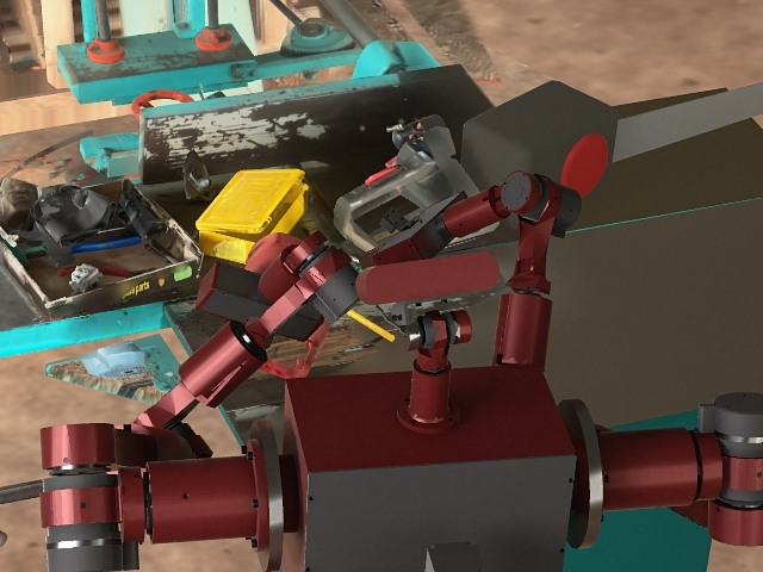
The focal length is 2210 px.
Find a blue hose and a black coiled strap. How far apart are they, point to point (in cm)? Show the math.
Blue hose: pixel (99, 247), depth ≈ 339.5 cm
Black coiled strap: pixel (61, 230), depth ≈ 334.7 cm
Gap in the image plane ≈ 5.7 cm
Depth gap = 339.5 − 334.7 = 4.8 cm
Total distance = √(gap in the image plane² + depth gap²) = √(5.7² + 4.8²) = 7.5 cm
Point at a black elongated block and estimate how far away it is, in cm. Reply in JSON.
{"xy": [153, 230], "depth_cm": 338.6}
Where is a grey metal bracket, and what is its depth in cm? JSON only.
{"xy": [197, 188], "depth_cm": 354.1}
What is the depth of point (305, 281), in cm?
280.8
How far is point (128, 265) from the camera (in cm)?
337.6
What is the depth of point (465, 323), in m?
2.443
